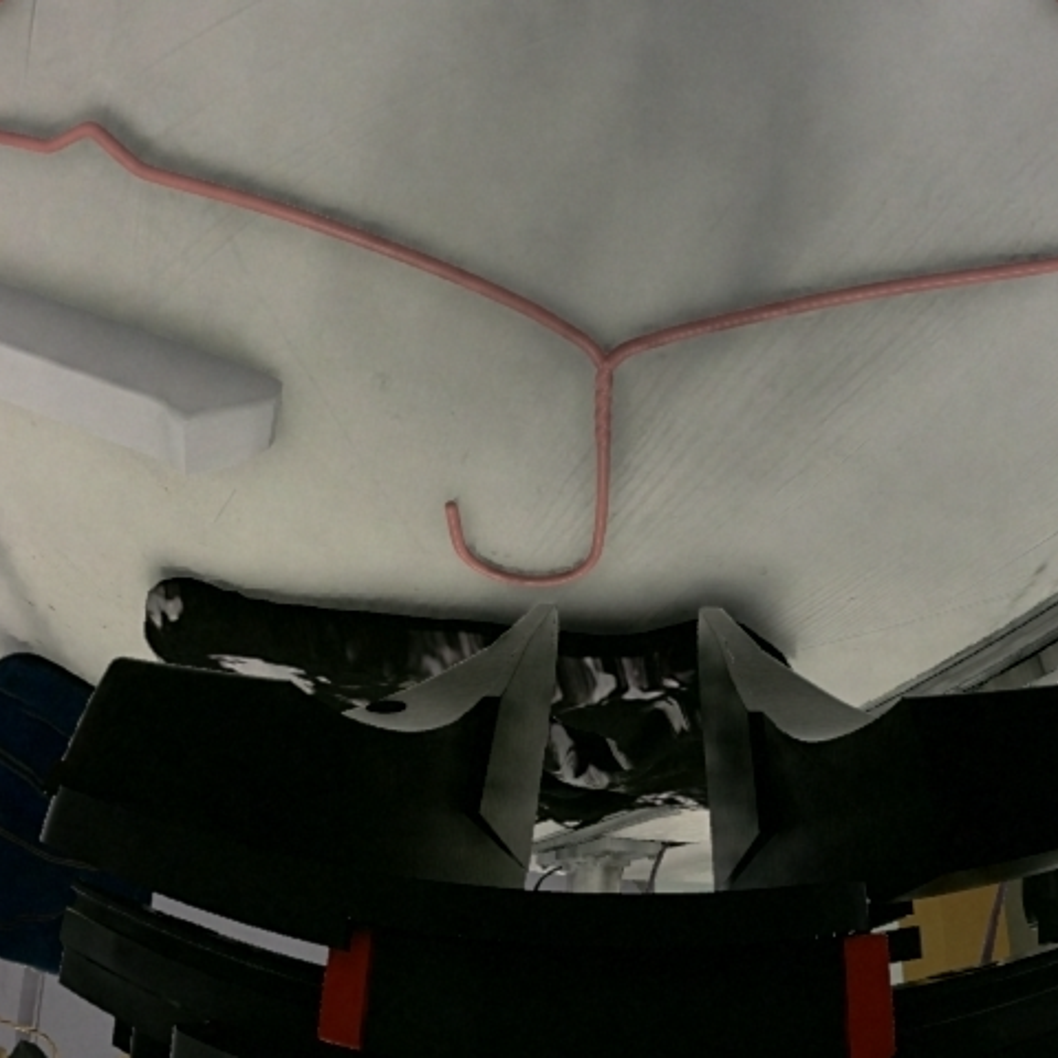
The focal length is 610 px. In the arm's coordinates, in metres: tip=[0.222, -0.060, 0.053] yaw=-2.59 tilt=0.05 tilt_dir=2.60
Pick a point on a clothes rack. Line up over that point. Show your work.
Clothes rack: at (166, 411)
Spot straight below the gripper: (625, 454)
Error right in the picture ≈ -0.126 m
Error up in the picture ≈ 0.048 m
Picture right, in the arm's axes = (cos(yaw), sin(yaw)) = (cos(-2.59), sin(-2.59)) = (-0.852, -0.524)
Picture up, in the arm's axes = (-sin(yaw), cos(yaw)) = (0.524, -0.852)
Move = error right × picture right + error up × picture up = -0.126 × (-0.852, -0.524) + 0.048 × (0.524, -0.852) = (0.133, 0.025) m
Goal = tip + move = (0.222, -0.060) + (0.133, 0.025) = (0.355, -0.035) m
Length of the move = √(0.133² + 0.025²) = 0.135 m
Lined up before the move (within 0.02 m)? 0.135 ≥ 0.02, so no
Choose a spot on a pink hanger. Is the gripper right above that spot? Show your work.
Pink hanger: at (653, 338)
Spot straight below the gripper: (625, 454)
Error right in the picture ≈ 0.008 m
Error up in the picture ≈ 0.045 m
Picture right, in the arm's axes = (cos(yaw), sin(yaw)) = (cos(-2.59), sin(-2.59)) = (-0.852, -0.524)
Picture up, in the arm's axes = (-sin(yaw), cos(yaw)) = (0.524, -0.852)
Move = error right × picture right + error up × picture up = 0.008 × (-0.852, -0.524) + 0.045 × (0.524, -0.852) = (0.017, -0.043) m
Goal = tip + move = (0.222, -0.060) + (0.017, -0.043) = (0.239, -0.103) m
Length of the move = √(0.017² + (-0.043)²) = 0.046 m
Lined up (within 0.02 m)? 0.046 ≥ 0.02, so no
